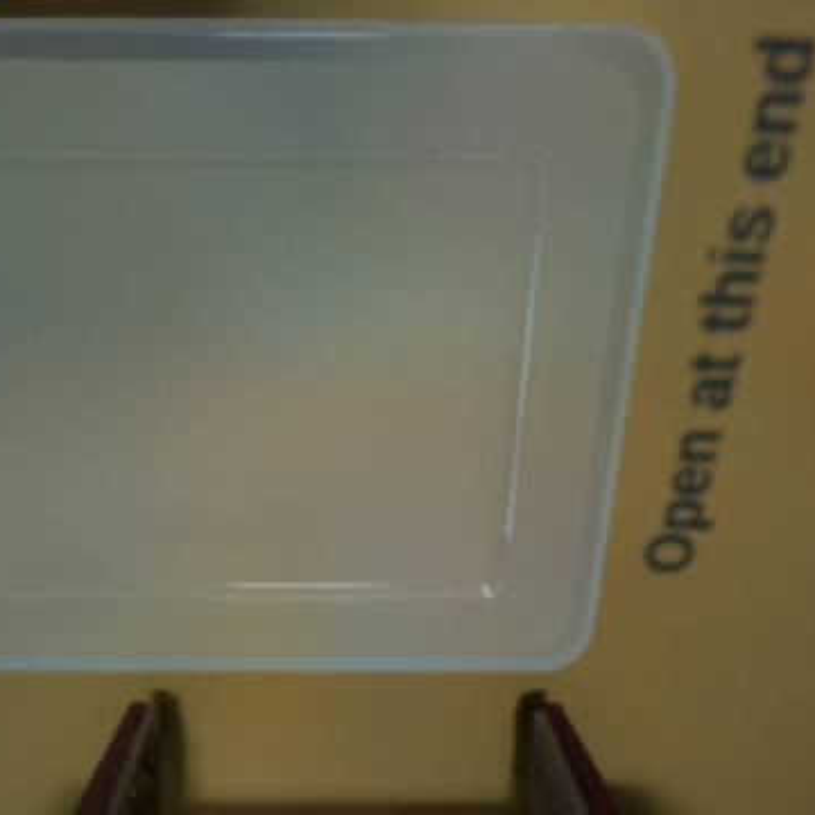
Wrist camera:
Relative to the gripper's current aim, how far over and up or down is the surface at (653, 392) in cm? Digits only. Count left and up as positive. Answer: -5.8, 7.5
am i left of the surface at (813, 399)
Answer yes or no. Answer: Yes
offset fingertips→the surface at (775, 517), gripper frame, all three axes
[cm] Digits only. Count left and up and forward as positive. Answer: -8.7, 4.8, 0.9
